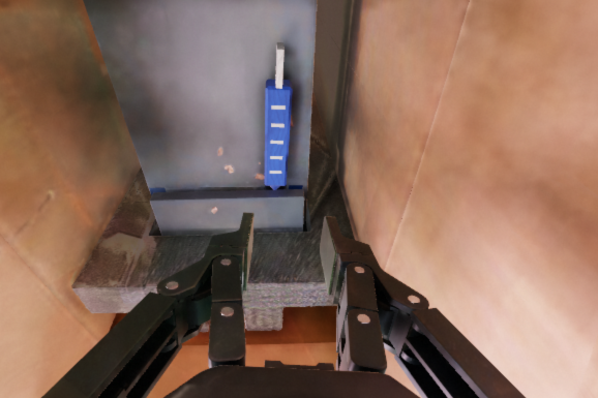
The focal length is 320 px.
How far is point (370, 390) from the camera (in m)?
0.074
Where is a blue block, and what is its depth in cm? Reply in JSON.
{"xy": [275, 95], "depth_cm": 24.9}
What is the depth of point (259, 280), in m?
0.288
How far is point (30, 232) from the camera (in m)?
0.252
